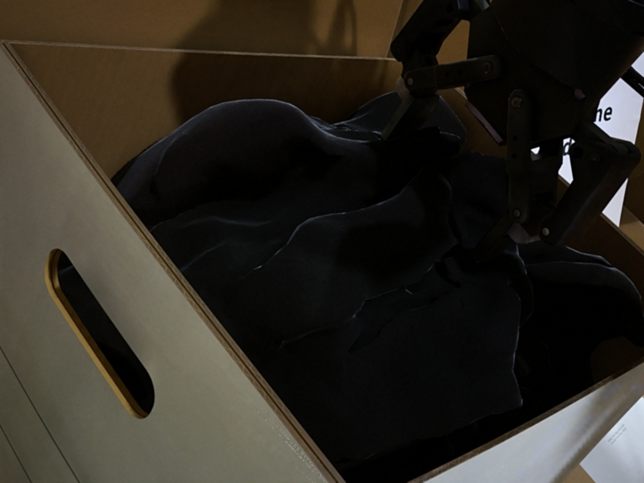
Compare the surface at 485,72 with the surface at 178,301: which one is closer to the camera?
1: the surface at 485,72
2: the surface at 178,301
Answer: 2
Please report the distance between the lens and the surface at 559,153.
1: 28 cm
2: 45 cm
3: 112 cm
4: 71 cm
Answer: 2
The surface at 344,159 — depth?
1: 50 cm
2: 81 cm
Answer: 1
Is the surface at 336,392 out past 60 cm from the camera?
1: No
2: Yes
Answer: 1
